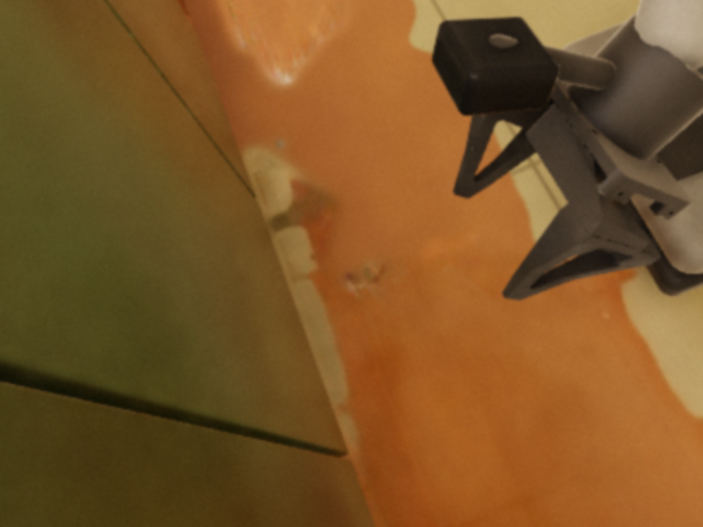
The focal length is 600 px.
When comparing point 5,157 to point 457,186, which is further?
point 457,186

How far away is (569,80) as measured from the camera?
0.266 meters

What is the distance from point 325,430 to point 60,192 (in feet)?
1.839

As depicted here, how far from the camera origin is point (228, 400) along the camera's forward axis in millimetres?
507

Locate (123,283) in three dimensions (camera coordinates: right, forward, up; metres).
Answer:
(-0.148, 0.403, -0.012)

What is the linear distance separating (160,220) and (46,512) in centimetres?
31.9

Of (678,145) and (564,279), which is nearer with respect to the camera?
(564,279)

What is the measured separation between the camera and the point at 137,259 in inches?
17.41

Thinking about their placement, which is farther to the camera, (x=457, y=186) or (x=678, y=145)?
(x=678, y=145)

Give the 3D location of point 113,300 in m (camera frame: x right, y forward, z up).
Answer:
(-0.145, 0.378, -0.022)

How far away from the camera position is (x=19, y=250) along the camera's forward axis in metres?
0.302

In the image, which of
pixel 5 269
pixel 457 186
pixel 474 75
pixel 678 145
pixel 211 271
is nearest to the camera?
pixel 474 75

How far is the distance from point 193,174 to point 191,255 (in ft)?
0.583

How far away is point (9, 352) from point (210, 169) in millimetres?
589

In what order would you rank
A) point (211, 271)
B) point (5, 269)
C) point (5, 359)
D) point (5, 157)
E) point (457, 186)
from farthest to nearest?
point (211, 271)
point (457, 186)
point (5, 157)
point (5, 269)
point (5, 359)

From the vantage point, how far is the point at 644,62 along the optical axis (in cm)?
26.2

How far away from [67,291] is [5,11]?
20.9 cm

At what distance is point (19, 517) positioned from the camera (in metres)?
0.231

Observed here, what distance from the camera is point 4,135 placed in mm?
334

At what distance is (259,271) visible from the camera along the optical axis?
86.0 cm

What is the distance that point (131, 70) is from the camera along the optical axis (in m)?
0.647

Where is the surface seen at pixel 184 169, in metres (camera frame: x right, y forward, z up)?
(-0.187, 0.689, 0.108)

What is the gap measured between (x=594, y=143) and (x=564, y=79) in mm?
33
